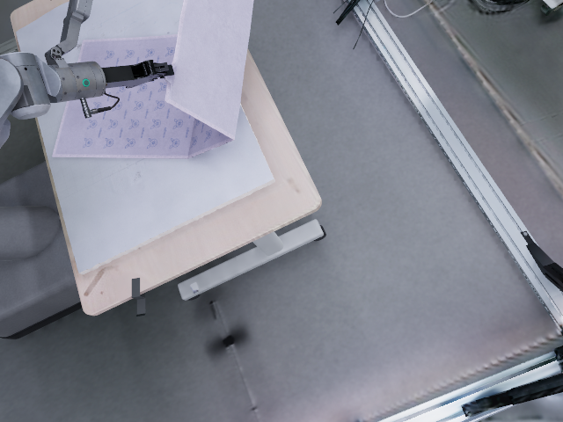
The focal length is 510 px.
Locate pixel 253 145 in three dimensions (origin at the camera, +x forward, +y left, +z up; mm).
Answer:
(1177, 64, 152)

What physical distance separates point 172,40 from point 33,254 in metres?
0.840

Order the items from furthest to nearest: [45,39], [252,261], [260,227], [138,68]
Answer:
[252,261]
[45,39]
[260,227]
[138,68]

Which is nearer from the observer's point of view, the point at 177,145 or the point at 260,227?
the point at 260,227

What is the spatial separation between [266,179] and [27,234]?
0.896 m

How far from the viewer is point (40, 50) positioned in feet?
4.673

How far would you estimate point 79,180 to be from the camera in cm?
125.2

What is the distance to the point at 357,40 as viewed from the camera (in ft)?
6.218

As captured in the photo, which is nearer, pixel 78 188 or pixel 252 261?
pixel 78 188

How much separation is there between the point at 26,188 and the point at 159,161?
0.778 metres

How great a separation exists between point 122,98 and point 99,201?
28.2cm

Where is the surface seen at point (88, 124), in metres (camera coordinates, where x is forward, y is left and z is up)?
(1.296, 0.494, 0.222)

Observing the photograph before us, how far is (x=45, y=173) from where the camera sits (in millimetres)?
1739

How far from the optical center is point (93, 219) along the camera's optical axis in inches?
47.53

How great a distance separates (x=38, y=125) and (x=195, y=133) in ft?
1.574

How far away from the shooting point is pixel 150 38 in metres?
1.341

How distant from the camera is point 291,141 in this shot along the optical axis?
1.181m

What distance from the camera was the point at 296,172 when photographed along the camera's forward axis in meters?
1.153

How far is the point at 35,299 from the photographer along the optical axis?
1605 millimetres

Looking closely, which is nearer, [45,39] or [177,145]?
[177,145]

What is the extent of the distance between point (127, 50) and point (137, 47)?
0.031 m

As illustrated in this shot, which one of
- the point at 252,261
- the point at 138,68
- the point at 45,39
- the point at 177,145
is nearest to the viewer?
the point at 138,68

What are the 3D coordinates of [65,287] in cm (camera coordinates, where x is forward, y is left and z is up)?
(160.6, 68.5, -24.4)
